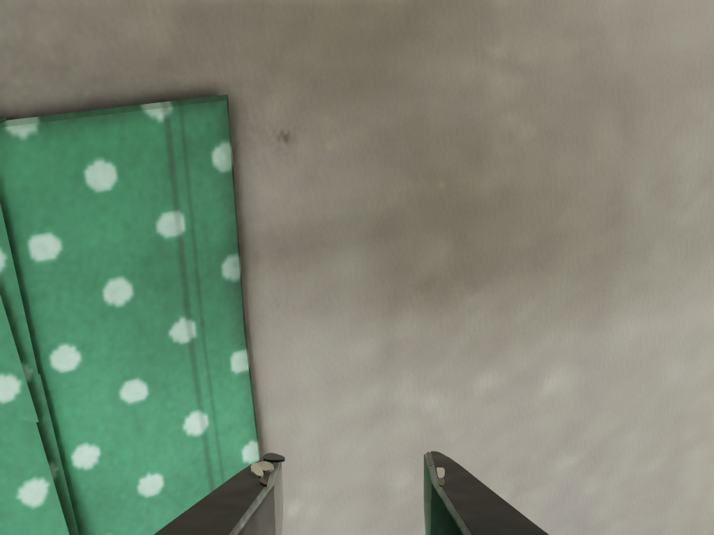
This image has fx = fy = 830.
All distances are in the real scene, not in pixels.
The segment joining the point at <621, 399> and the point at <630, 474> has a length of 50 mm.
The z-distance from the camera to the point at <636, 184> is 335 mm.
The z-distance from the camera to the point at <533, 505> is 382 mm.
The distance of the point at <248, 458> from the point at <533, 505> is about 158 mm.
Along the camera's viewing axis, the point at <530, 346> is 342 mm out.
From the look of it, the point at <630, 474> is 408 mm from the camera.
